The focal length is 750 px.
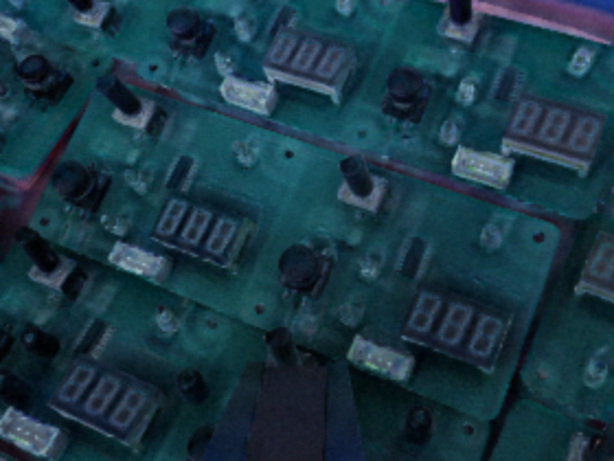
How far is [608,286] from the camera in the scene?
174 millimetres

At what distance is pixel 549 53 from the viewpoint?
20.3 cm

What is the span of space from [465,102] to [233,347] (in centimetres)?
9.1

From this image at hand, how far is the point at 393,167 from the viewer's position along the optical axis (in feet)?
0.675

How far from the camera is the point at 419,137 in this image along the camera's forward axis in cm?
20.3

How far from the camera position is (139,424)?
17.6 cm

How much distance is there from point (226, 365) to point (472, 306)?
64mm

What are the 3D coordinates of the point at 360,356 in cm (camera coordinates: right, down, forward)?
(1.3, 3.1, 18.3)

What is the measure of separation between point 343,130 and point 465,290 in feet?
0.189

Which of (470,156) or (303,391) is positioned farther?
(470,156)

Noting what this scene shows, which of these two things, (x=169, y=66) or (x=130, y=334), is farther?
(x=169, y=66)

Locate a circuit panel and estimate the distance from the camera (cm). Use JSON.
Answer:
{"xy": [459, 273], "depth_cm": 18.5}

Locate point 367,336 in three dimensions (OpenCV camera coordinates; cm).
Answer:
(1.5, 2.6, 18.6)

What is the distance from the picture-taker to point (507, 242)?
18.5cm

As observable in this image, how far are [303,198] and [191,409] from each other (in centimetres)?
6.1

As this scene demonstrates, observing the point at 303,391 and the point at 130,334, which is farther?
the point at 130,334

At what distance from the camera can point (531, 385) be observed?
177 millimetres

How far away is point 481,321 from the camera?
17.1 cm
